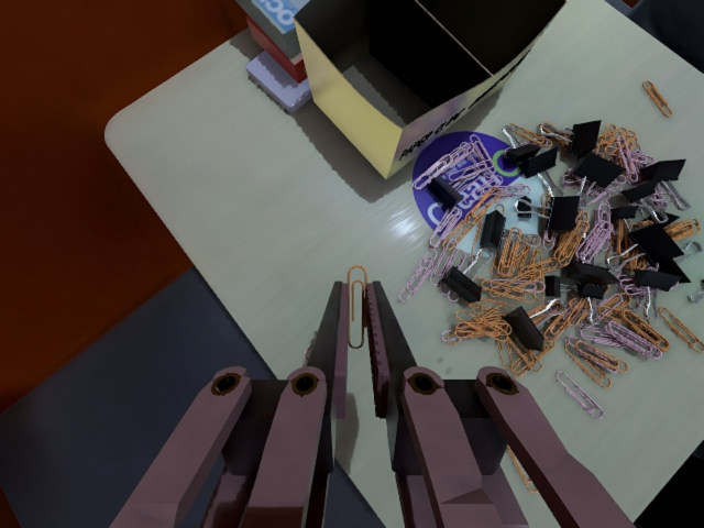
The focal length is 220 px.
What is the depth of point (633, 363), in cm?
19.1
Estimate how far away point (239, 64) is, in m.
0.247
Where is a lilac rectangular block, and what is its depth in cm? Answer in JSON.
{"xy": [290, 100], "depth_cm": 22.9}
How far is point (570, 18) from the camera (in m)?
0.253
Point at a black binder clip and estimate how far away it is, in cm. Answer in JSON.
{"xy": [530, 164], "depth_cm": 21.2}
